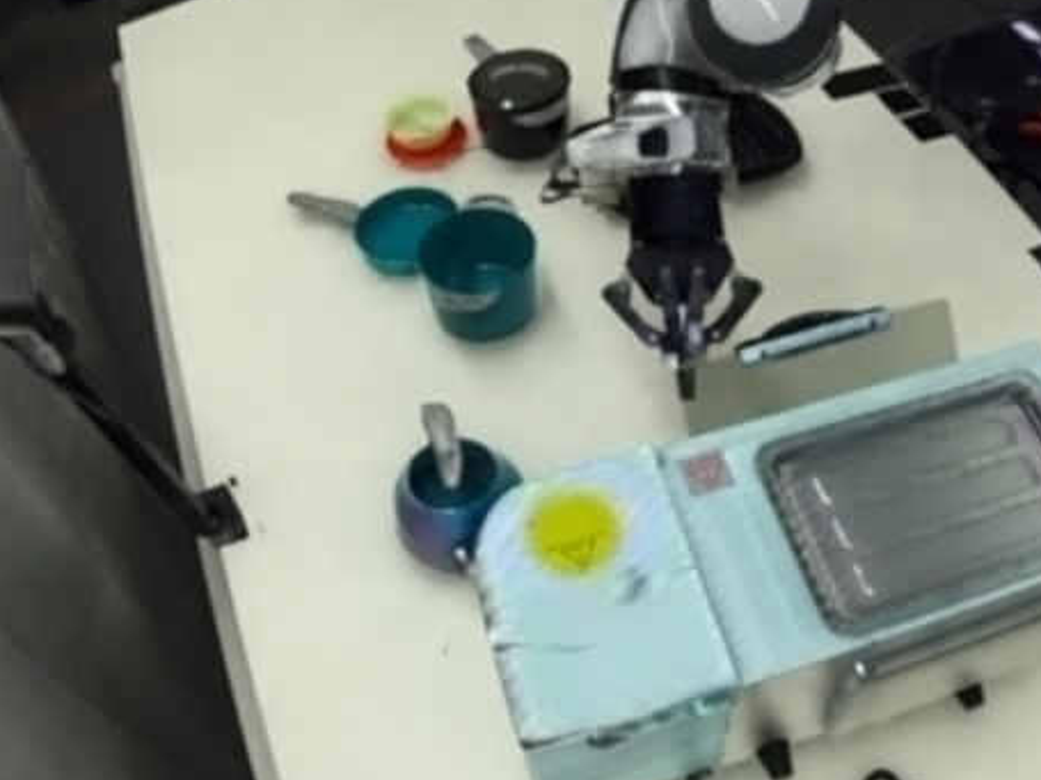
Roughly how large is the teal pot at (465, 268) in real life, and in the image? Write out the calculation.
True span ≈ 13.9 cm
Edges: (461, 205), (505, 338)
Apparent span = √((505 - 461)² + (338 - 205)²) = 140 px
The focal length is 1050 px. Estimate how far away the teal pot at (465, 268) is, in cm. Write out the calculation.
Distance from the camera = focal length × true span / apparent span = 1050 × 13.9 / 140 = 104.2 cm
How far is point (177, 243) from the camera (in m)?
1.132
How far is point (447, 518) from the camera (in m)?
0.831
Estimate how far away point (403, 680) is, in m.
0.840
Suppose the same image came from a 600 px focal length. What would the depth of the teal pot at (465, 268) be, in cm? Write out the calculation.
Distance from the camera = focal length × true span / apparent span = 600 × 13.9 / 140 = 59.6 cm
